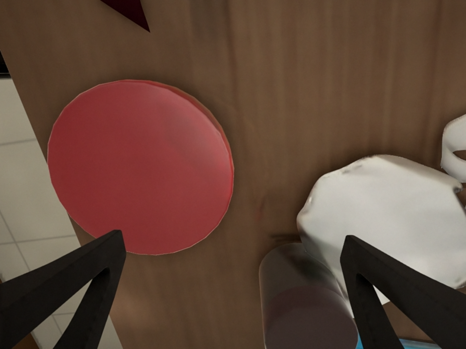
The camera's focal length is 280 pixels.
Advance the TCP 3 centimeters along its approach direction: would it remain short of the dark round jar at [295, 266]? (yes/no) yes
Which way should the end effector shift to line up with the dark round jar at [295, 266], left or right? right
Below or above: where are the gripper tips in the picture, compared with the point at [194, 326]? above
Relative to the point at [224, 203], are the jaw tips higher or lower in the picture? lower
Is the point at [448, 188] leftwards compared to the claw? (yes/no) no
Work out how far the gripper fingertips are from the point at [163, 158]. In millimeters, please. 70 millimeters
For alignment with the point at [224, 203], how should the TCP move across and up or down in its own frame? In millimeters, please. left 6 millimeters / down 15 millimeters
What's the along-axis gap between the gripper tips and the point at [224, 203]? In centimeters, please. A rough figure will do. 5 centimeters
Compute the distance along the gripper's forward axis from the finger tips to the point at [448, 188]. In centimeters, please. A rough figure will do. 6 centimeters
